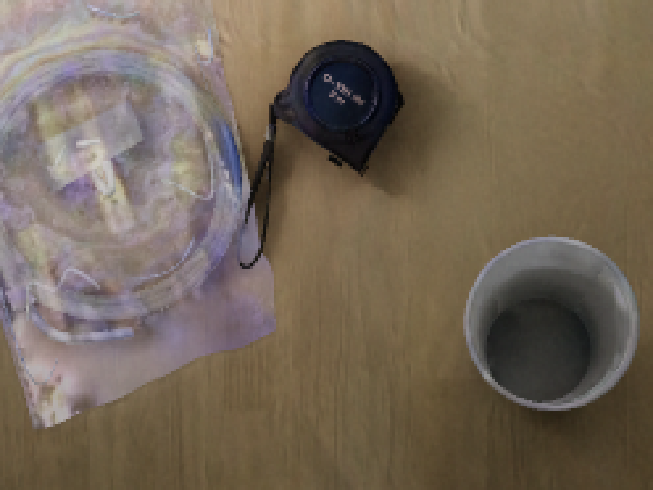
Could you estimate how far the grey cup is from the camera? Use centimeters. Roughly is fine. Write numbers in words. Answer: Two hundred sixty-six centimetres.
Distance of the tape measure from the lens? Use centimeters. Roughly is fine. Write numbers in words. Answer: Two hundred sixty-six centimetres.
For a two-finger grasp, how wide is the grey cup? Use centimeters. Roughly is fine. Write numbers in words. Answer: Nine centimetres.
